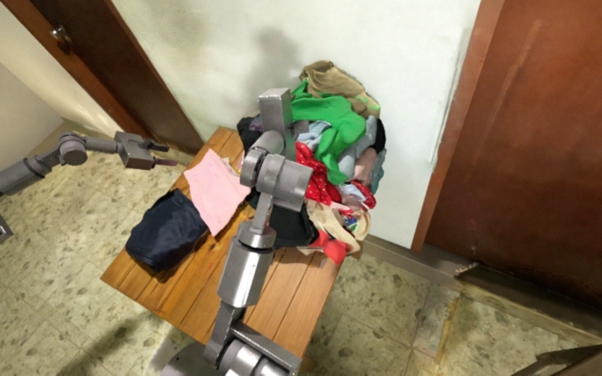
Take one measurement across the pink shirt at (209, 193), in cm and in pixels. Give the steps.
True size ≈ 18.1 cm
Edges: (196, 207), (230, 173)
Size in pixels = sqrt((230 - 196)^2 + (207 - 173)^2) = 48 px
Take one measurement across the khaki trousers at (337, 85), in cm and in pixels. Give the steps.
True size ≈ 22.6 cm
Edges: (301, 71), (373, 99)
Size in pixels = sqrt((373 - 301)^2 + (99 - 71)^2) = 77 px
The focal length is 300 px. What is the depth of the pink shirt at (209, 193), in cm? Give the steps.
Distance from the camera = focal length * true size / size in pixels = 300 * 18.1 / 48 = 113.1 cm
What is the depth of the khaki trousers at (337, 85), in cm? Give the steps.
Distance from the camera = focal length * true size / size in pixels = 300 * 22.6 / 77 = 88.1 cm
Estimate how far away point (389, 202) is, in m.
1.317
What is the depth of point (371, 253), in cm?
175.4
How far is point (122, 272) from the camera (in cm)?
110.3
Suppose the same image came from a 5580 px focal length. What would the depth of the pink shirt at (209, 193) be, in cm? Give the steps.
Distance from the camera = focal length * true size / size in pixels = 5580 * 18.1 / 48 = 2104.1 cm
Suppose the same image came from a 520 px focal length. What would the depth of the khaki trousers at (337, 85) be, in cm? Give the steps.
Distance from the camera = focal length * true size / size in pixels = 520 * 22.6 / 77 = 152.6 cm
